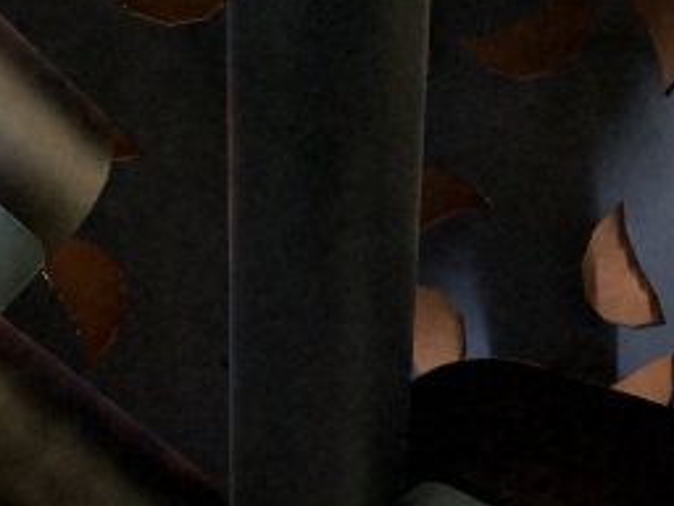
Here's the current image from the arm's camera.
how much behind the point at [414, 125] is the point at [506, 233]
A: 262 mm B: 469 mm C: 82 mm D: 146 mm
C
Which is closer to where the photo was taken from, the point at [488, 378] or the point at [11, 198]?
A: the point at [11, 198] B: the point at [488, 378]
A
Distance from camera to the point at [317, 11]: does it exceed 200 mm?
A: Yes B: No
B
